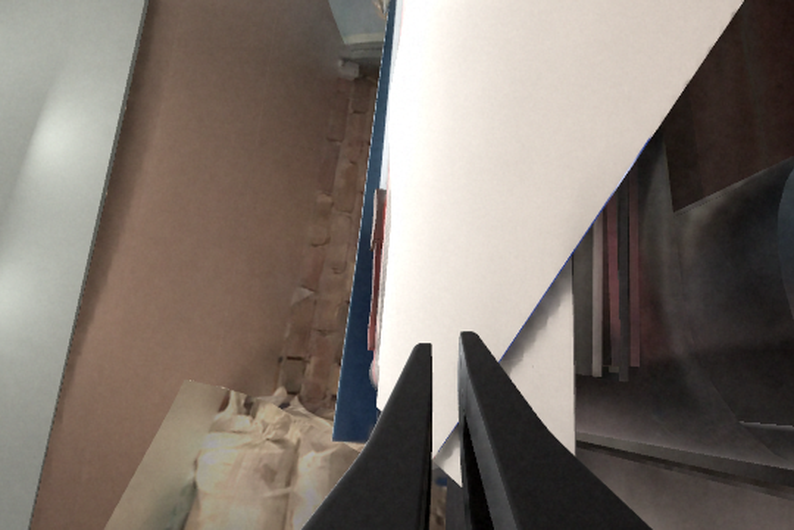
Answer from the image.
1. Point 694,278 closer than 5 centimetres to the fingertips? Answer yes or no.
No
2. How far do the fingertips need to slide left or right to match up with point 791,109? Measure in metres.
Approximately 0.135 metres right.
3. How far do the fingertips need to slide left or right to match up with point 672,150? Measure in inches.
From here, 4.8 inches right.
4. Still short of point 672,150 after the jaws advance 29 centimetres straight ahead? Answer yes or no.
No
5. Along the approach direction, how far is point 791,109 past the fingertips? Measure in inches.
Around 4.2 inches to go.
